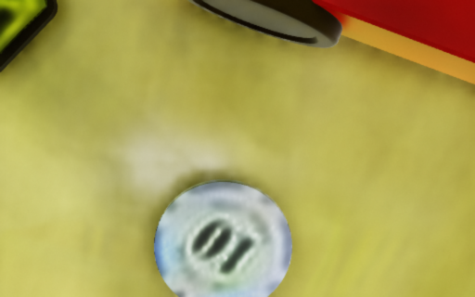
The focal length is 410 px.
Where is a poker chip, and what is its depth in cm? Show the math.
Location: (224, 254)
Endpoints: (154, 238), (291, 238)
Size in pixels = 291 - 154 = 137 px
Physical size ≈ 3.9 cm
Depth = focal length * physical size / size in pixels = 410 * 3.9 / 137 = 11.7 cm
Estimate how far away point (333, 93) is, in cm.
11.4
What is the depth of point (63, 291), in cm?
12.3
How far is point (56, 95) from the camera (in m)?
0.11
